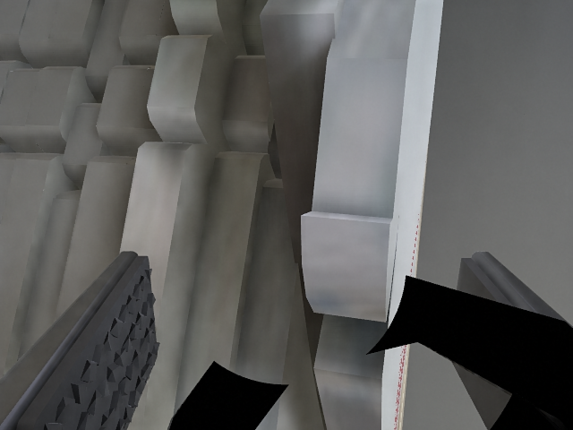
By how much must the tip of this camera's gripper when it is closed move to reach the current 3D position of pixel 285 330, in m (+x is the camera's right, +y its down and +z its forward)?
(-0.004, 0.016, 0.045)

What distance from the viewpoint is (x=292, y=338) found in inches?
6.18

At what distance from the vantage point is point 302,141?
0.404ft

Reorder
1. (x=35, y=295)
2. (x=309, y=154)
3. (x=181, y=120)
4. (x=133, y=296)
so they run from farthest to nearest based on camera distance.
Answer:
(x=35, y=295), (x=181, y=120), (x=309, y=154), (x=133, y=296)

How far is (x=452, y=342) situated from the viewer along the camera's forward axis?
0.02 m

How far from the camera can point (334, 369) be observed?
116mm

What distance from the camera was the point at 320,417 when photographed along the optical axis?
226 millimetres

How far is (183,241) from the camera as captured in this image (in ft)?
0.48

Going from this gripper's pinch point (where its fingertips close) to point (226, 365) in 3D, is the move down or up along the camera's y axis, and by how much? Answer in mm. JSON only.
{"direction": "down", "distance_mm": 25}

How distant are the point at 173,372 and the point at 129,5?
0.13 meters

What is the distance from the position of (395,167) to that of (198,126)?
0.07 m

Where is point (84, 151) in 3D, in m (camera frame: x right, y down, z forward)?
(-0.074, -0.023, 0.180)

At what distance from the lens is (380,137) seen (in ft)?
0.32

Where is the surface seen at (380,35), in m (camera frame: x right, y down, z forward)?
(0.020, -0.037, 0.102)

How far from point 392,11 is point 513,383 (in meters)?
0.10

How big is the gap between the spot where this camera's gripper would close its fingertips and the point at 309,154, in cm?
4.0

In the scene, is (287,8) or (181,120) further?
(181,120)

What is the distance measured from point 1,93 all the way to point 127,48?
54mm

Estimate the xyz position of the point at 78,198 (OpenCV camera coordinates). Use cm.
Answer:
(-7.5, -0.6, 17.8)

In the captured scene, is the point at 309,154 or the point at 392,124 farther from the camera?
the point at 309,154

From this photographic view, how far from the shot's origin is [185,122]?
148mm

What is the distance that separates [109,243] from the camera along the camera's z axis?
164 millimetres

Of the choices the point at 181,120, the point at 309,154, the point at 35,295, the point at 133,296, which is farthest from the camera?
the point at 35,295

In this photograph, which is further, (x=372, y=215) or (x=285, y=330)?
(x=285, y=330)

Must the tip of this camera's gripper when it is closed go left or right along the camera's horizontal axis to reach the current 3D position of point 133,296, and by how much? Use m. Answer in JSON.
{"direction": "left", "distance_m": 0.032}

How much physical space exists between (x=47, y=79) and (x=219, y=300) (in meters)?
0.11
